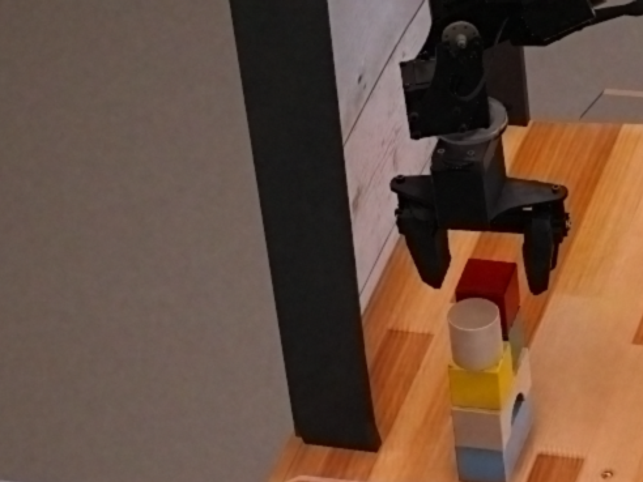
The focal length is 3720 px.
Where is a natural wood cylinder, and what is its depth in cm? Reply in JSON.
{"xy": [473, 341], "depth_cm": 206.9}
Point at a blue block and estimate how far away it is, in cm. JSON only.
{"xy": [473, 463], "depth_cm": 213.0}
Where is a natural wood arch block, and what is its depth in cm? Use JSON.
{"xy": [467, 427], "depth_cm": 211.2}
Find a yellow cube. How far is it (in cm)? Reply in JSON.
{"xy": [461, 385], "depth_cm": 209.4}
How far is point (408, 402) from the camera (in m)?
2.20
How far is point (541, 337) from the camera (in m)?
2.24
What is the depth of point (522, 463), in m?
2.15
